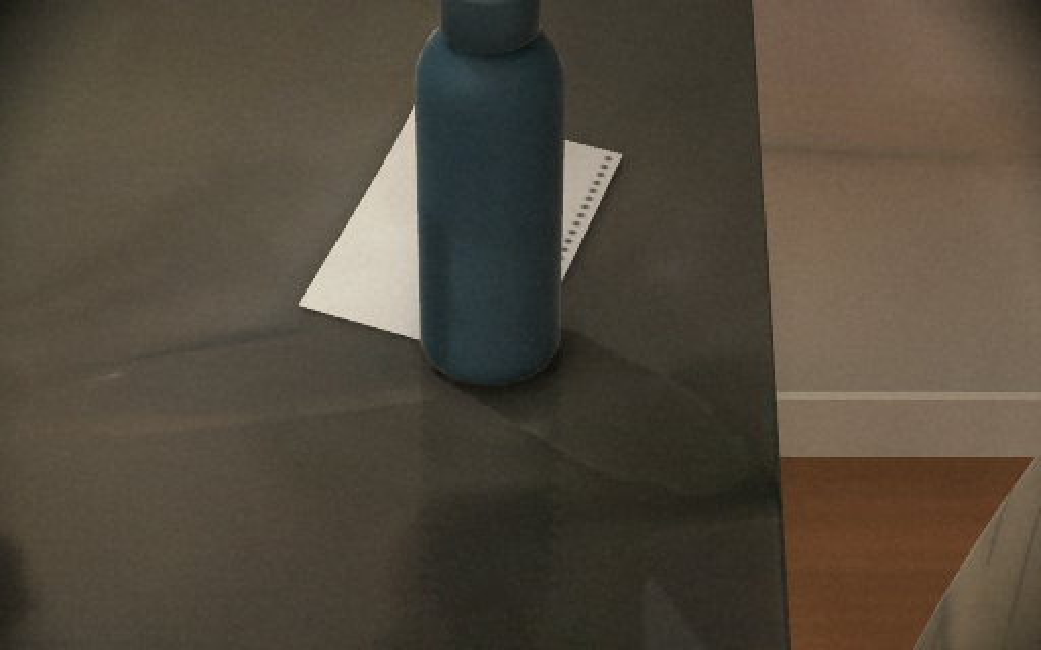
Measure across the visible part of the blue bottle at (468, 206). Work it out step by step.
Real size ≈ 6.8 cm
Edges: (417, 206), (563, 206)
Apparent size = 563 - 417 = 146 px
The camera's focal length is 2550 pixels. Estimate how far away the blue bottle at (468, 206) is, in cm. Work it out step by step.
Depth = focal length * real size / apparent size = 2550 * 6.8 / 146 = 118.8 cm
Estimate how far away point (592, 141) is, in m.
1.40
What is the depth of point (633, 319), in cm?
127.9
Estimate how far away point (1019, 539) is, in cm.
112.7
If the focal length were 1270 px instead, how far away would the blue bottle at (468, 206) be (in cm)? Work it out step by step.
Depth = focal length * real size / apparent size = 1270 * 6.8 / 146 = 59.2 cm
